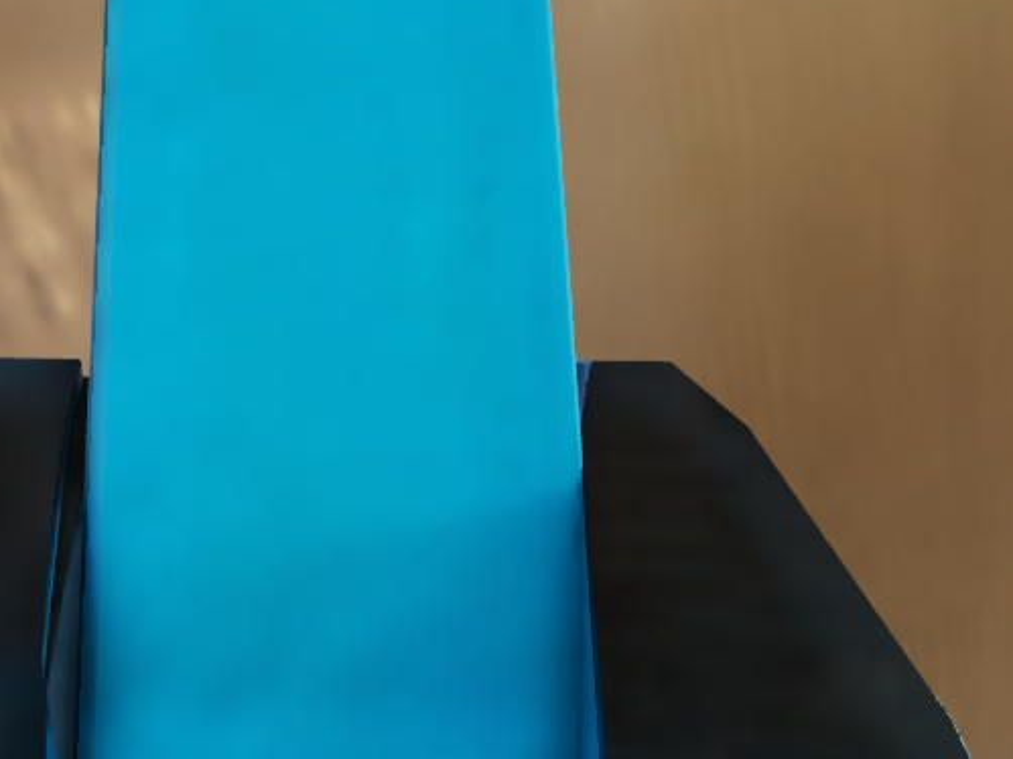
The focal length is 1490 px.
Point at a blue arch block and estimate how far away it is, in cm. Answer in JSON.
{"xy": [331, 356], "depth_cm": 9.2}
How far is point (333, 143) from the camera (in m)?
0.096
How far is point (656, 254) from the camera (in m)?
0.190
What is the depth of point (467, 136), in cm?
9.7
